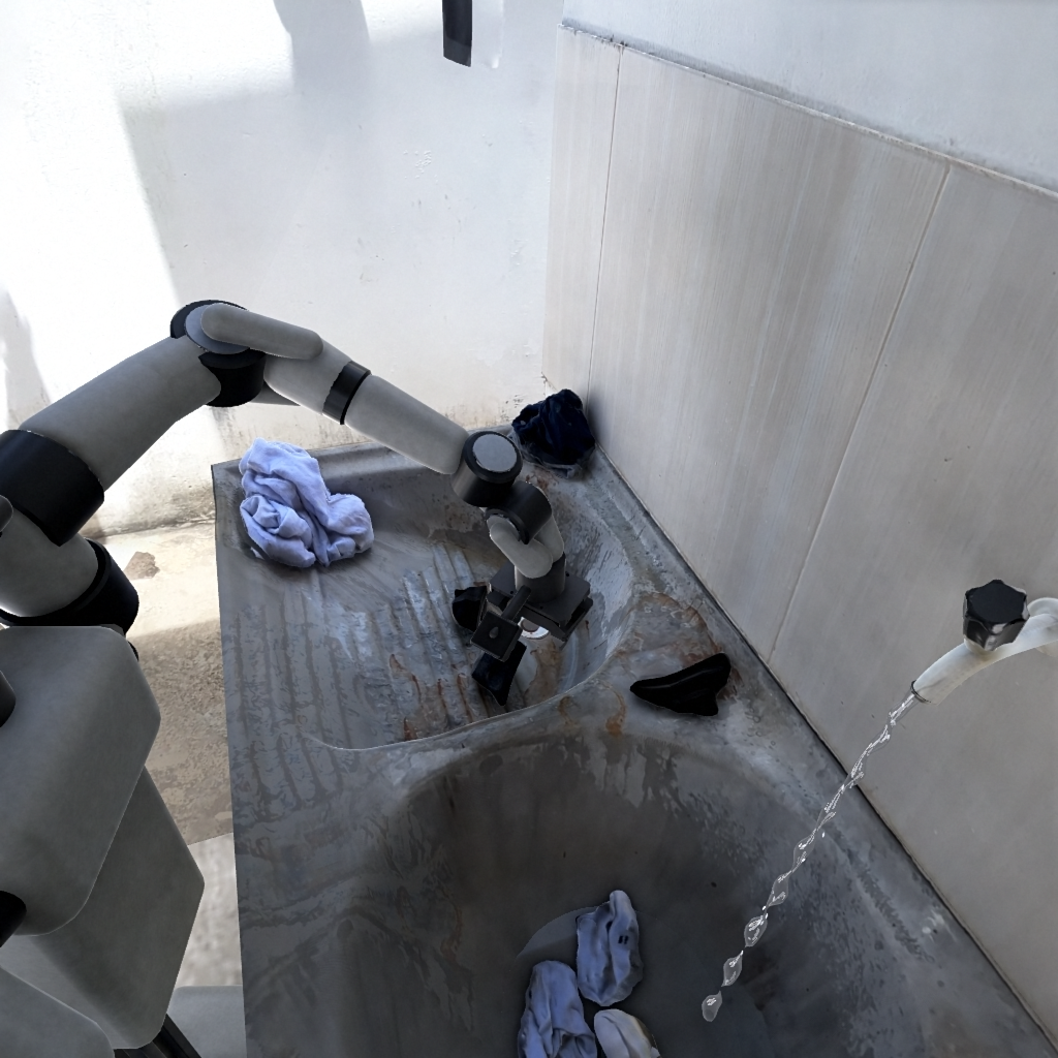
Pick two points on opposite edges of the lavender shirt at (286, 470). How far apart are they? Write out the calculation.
True span ≈ 13.6 cm
Endpoints: (250, 448), (330, 497)
Span in the image = √((330 − 250)² + (497 − 448)²) = 94 px
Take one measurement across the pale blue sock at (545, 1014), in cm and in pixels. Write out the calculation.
True span ≈ 4.8 cm
Endpoints: (525, 1009), (570, 1020)
Span in the image = √((570 − 525)² + (1020 − 1009)²) = 46 px
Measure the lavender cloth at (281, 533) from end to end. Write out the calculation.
True span ≈ 13.7 cm
Endpoints: (246, 499), (312, 564)
Span in the image = √((312 − 246)² + (564 − 499)²) = 93 px
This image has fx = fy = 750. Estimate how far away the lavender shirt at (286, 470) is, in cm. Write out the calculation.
Distance from the camera = focal length × true span ÷ span in the image = 750 × 13.6 ÷ 94 = 108.5 cm
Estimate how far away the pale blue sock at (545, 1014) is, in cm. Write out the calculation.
Distance from the camera = focal length × true span ÷ span in the image = 750 × 4.8 ÷ 46 = 78.3 cm
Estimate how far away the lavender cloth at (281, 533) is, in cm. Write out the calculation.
Distance from the camera = focal length × true span ÷ span in the image = 750 × 13.7 ÷ 93 = 110.5 cm
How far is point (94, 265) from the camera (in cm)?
208.8
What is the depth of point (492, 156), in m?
2.271
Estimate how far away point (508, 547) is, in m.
0.779
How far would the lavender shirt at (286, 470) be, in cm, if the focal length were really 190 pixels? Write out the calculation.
Distance from the camera = focal length × true span ÷ span in the image = 190 × 13.6 ÷ 94 = 27.5 cm
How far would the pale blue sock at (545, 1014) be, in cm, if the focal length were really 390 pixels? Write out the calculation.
Distance from the camera = focal length × true span ÷ span in the image = 390 × 4.8 ÷ 46 = 40.7 cm
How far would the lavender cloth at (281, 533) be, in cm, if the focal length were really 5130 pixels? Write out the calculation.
Distance from the camera = focal length × true span ÷ span in the image = 5130 × 13.7 ÷ 93 = 755.7 cm
